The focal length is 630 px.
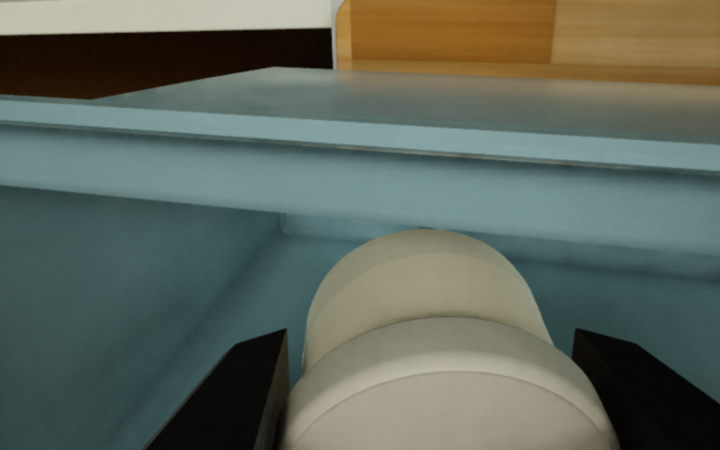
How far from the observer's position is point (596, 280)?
18.3 centimetres

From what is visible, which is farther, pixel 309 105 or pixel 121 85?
pixel 121 85

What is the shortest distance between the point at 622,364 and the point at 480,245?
0.091ft

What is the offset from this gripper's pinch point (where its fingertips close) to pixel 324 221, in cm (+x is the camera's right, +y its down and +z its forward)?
(-2.2, -2.9, 10.7)

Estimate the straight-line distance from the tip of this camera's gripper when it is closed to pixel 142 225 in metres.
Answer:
0.074

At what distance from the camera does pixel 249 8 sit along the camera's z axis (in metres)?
0.198

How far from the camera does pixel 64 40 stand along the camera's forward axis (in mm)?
339

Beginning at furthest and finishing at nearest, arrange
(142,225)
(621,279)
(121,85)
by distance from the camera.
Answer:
(121,85)
(621,279)
(142,225)

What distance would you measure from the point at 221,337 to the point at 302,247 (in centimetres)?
4.6

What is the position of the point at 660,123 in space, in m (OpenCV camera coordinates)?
(0.049, -0.016, 0.102)

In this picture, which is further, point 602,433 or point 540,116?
point 540,116

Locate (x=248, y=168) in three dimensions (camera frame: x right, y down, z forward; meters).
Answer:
(-0.011, -0.005, 0.060)

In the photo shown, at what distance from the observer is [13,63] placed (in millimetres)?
355

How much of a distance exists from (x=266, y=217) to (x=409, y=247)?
10.9 cm

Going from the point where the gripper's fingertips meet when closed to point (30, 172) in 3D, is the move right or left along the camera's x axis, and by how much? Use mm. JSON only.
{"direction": "left", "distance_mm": 46}

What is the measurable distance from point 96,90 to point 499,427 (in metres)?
0.338

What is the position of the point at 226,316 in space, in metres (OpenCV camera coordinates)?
(-0.037, 0.025, 0.175)

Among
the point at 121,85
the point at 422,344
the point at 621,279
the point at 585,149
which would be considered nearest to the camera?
the point at 585,149

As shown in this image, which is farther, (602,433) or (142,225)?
(142,225)

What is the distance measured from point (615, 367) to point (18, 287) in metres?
0.093

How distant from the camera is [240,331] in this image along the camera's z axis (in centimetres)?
16.9

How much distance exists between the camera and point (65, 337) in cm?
11.6

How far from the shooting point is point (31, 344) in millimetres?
108

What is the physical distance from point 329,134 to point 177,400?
11.9 cm

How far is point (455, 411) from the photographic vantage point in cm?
7.3

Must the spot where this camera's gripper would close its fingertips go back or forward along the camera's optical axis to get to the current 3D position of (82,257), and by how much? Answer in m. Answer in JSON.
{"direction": "forward", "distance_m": 0.019}

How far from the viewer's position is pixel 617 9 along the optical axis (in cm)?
16.3
